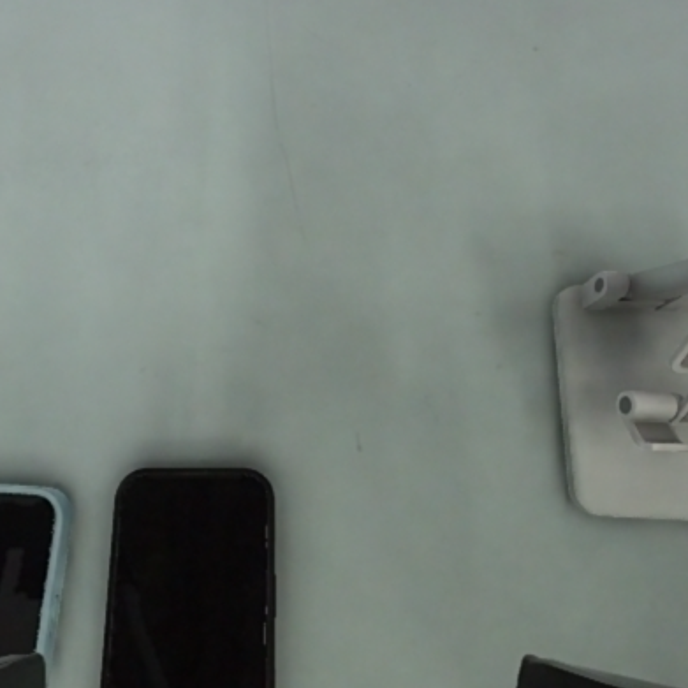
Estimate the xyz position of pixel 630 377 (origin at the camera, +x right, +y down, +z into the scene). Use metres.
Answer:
(0.130, 0.019, 0.244)

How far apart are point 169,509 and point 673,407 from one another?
0.21m

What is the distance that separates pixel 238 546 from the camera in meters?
0.20

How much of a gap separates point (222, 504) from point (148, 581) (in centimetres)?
4.7

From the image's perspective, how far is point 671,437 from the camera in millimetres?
191

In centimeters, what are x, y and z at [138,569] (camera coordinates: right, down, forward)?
(-9.6, 10.4, 18.9)

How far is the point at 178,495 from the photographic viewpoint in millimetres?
201

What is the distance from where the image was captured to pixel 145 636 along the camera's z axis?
0.595 ft

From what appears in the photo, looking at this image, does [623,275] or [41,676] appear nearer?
[41,676]

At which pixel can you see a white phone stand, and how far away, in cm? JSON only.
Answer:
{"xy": [630, 358], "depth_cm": 24.7}

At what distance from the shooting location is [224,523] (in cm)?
19.9

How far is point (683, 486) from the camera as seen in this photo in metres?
0.23

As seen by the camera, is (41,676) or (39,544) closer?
(41,676)

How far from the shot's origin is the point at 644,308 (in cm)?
25.6

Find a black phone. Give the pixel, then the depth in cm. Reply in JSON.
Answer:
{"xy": [185, 546], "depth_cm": 19.4}

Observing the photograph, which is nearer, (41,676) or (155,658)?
(41,676)

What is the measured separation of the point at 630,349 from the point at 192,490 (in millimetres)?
220

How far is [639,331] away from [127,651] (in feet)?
0.92

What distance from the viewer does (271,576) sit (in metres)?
0.19
